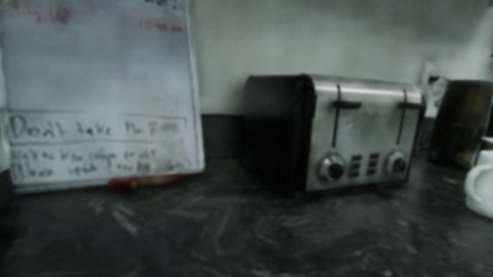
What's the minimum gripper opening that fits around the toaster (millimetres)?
179
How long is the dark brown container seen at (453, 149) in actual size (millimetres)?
190
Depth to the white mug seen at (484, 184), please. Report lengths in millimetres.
380
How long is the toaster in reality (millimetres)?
321
